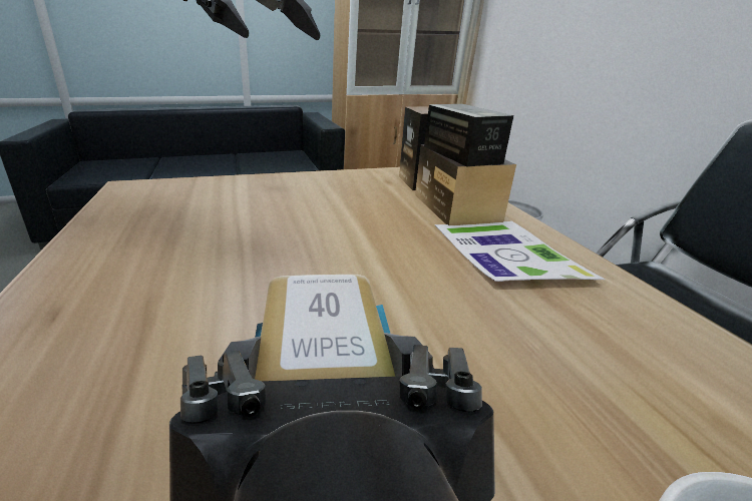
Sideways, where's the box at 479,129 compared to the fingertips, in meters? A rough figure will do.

0.24 m right

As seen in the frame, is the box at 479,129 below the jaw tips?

no

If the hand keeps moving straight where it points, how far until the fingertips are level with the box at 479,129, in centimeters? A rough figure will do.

31 cm

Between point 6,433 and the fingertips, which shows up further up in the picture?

the fingertips

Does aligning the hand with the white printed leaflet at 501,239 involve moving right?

yes

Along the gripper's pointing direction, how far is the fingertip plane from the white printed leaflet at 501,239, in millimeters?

331 mm

